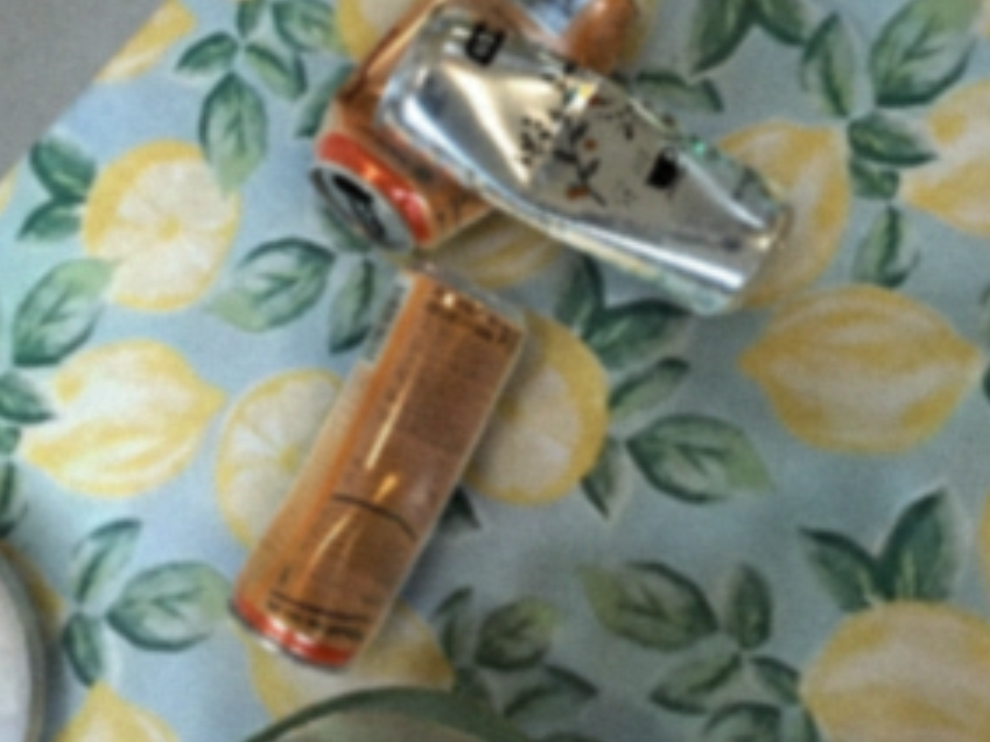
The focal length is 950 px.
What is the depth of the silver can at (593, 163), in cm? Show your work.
Physical span: about 15.1 cm
Endpoints: (402, 59), (776, 263)
Span in pixels = sqrt((776 - 402)^2 + (263 - 59)^2) = 426 px
Distance from the camera = focal length * physical span / span in pixels = 950 * 15.1 / 426 = 33.7 cm
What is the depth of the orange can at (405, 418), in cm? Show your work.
Physical span: about 15.1 cm
Endpoints: (280, 656), (477, 283)
Span in pixels = sqrt((477 - 280)^2 + (656 - 283)^2) = 422 px
Distance from the camera = focal length * physical span / span in pixels = 950 * 15.1 / 422 = 34.0 cm
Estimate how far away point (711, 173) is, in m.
0.342
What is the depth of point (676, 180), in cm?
34.2
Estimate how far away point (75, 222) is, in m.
0.434
